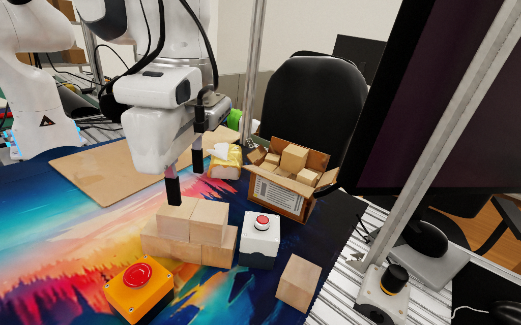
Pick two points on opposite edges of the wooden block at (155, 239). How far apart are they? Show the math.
Actual span ≈ 8.0 cm
Edge pixels: (151, 216), (158, 256)
Span in pixels = sqrt((158 - 151)^2 + (256 - 216)^2) = 41 px
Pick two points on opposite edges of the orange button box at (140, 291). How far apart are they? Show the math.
Actual span ≈ 9.0 cm
Edge pixels: (121, 272), (160, 311)
Span in pixels = sqrt((160 - 121)^2 + (311 - 272)^2) = 55 px
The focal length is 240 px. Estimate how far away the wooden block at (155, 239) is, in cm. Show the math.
Distance from the camera = focal length * actual span / span in pixels = 240 * 8.0 / 41 = 46.8 cm
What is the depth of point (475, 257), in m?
0.588
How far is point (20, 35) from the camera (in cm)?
56.2
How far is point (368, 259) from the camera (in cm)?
48.2
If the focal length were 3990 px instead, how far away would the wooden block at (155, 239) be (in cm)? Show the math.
Distance from the camera = focal length * actual span / span in pixels = 3990 * 8.0 / 41 = 778.5 cm
